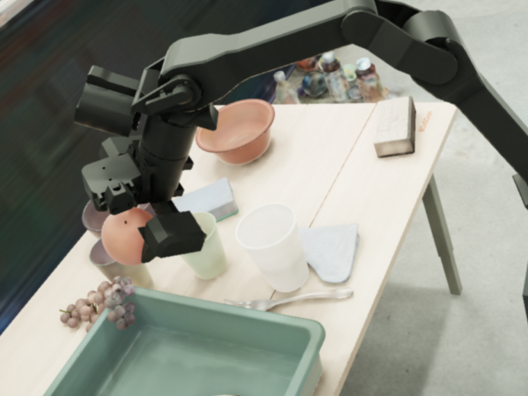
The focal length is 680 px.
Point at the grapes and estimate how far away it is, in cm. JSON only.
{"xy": [113, 293], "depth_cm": 97.4}
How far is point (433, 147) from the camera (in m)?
1.115
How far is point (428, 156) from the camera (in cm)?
110.2
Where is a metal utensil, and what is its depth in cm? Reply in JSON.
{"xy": [332, 293], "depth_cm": 93.8}
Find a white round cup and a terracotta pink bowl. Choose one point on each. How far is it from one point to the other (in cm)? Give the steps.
White round cup: at (275, 248), depth ≈ 90.9 cm
Terracotta pink bowl: at (241, 142), depth ≈ 131.7 cm
Gap across the image ≈ 15.2 cm
Depth gap = 131.7 − 90.9 = 40.8 cm
Straight-line distance = √(gap across the image² + depth gap²) = √(15.2² + 40.8²) = 43.5 cm
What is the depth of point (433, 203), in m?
1.267
